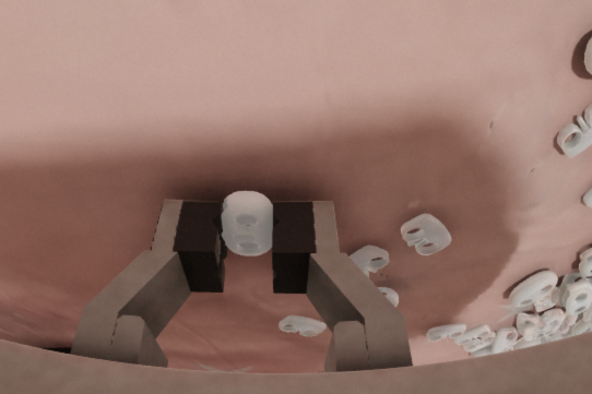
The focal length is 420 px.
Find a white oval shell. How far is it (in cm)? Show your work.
Location: (260, 233)
Edges: (221, 223), (273, 223)
Apparent size = 273 - 221 = 52 px
True size ~ 1.2 cm
Distance from the camera = focal length * true size / apparent size = 420 * 1.2 / 52 = 9.7 cm
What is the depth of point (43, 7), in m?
0.075
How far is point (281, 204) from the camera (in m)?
0.097
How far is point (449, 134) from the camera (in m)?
0.096
